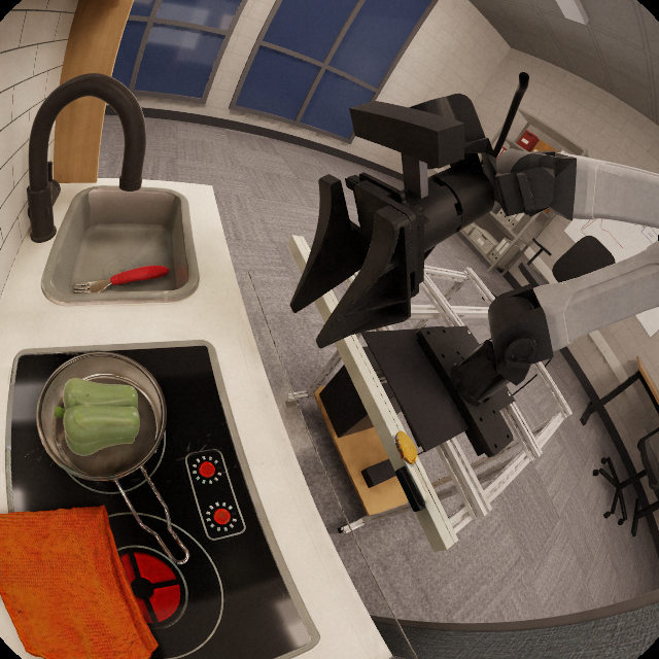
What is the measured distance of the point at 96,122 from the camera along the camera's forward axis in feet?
0.906

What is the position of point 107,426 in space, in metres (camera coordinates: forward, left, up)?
(0.151, 0.137, -0.060)

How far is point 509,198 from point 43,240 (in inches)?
18.92

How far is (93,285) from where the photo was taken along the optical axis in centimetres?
31.6

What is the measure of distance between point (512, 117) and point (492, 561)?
1416 millimetres

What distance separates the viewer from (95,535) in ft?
0.411

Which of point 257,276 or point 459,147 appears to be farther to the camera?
point 257,276

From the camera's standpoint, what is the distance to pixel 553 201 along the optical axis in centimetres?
19.9

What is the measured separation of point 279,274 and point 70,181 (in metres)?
1.134

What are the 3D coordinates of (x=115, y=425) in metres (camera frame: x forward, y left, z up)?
(0.155, 0.133, -0.060)

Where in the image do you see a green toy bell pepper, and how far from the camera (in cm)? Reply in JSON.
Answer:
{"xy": [84, 428], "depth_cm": 13.9}

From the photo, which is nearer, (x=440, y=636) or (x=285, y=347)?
(x=440, y=636)

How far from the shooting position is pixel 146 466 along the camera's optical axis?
0.181 meters

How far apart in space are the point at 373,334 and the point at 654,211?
1.179ft

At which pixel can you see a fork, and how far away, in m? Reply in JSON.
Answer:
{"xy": [155, 273], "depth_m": 0.367}

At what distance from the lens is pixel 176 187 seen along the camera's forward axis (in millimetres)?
424

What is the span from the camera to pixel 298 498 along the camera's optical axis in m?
0.221

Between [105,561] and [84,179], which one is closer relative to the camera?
[105,561]

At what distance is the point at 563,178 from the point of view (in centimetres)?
18.5
